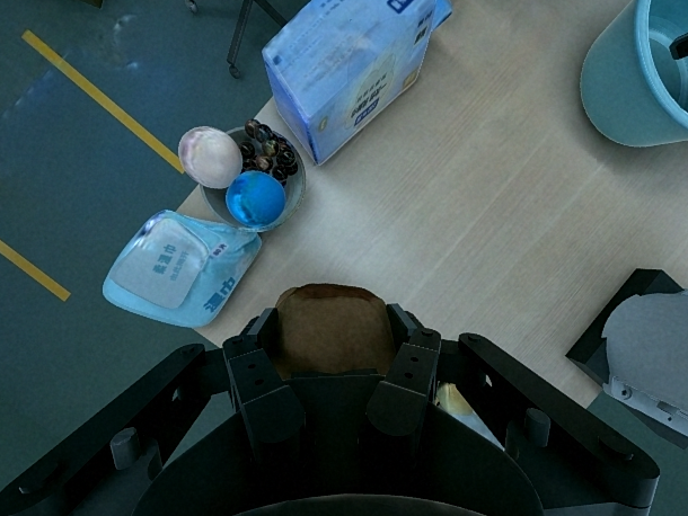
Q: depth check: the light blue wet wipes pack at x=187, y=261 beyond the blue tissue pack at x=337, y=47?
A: yes
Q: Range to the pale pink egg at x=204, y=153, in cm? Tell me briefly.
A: Its depth is about 21.1 cm.
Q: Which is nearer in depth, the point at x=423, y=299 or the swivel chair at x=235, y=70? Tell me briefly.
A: The closer one is the point at x=423, y=299.
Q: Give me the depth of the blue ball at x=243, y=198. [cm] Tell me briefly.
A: The depth is 22.9 cm.
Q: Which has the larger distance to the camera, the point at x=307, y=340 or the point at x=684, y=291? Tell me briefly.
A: The point at x=684, y=291 is the farther one.
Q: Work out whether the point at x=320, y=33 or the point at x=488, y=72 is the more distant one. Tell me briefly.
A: The point at x=488, y=72, it's more distant.
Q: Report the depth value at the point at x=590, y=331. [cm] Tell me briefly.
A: Maybe 34.4 cm.
